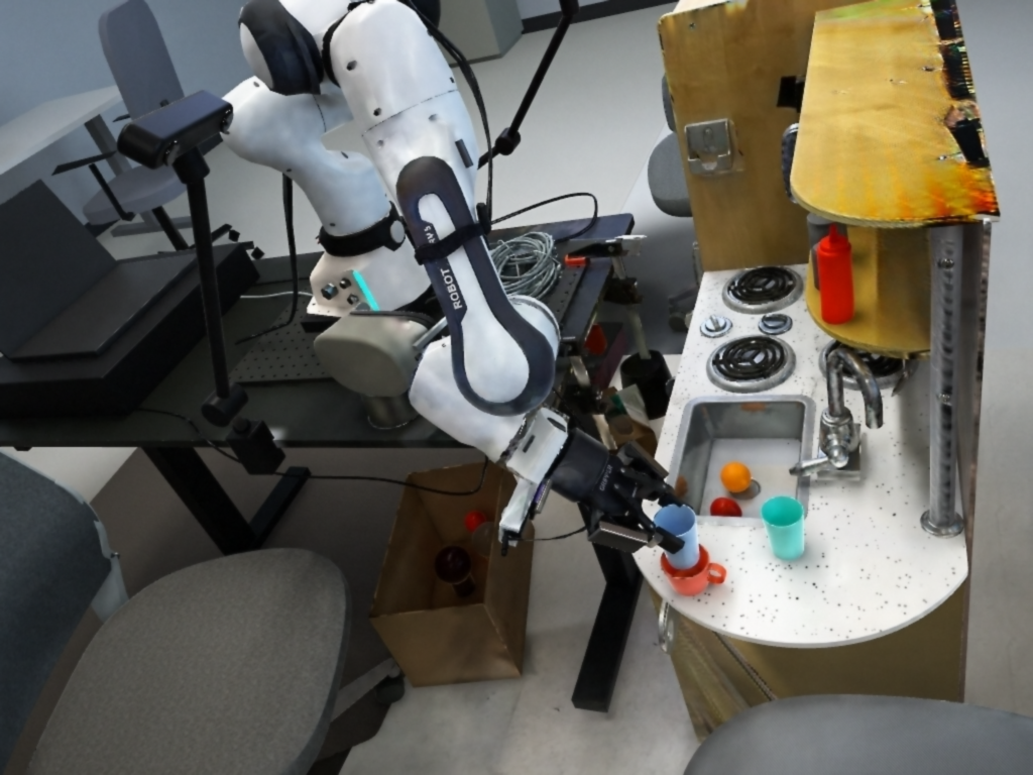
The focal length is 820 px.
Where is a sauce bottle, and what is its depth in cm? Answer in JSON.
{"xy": [828, 264], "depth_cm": 86.5}
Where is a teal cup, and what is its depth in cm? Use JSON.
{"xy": [784, 532], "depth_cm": 94.4}
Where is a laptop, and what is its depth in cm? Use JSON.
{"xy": [64, 278], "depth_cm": 168.9}
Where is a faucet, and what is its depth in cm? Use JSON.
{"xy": [855, 363], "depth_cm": 92.8}
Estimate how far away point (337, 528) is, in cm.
212.4
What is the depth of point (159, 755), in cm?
115.8
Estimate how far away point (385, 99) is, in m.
0.78
